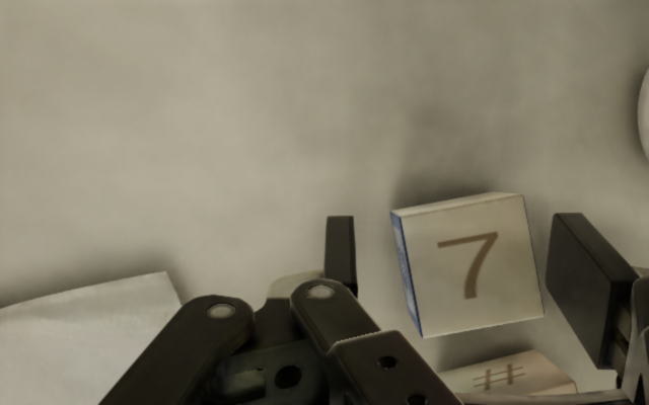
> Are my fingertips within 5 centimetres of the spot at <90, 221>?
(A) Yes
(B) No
(B) No
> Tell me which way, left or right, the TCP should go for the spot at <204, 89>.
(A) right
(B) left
(B) left
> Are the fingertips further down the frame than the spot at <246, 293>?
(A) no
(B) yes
(A) no
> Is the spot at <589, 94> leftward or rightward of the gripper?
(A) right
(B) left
(A) right
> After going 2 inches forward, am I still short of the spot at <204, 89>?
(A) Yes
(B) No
(B) No
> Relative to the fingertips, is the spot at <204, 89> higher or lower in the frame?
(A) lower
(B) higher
(B) higher
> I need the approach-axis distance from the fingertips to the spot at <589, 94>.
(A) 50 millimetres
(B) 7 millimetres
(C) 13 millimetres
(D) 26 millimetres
(D) 26 millimetres
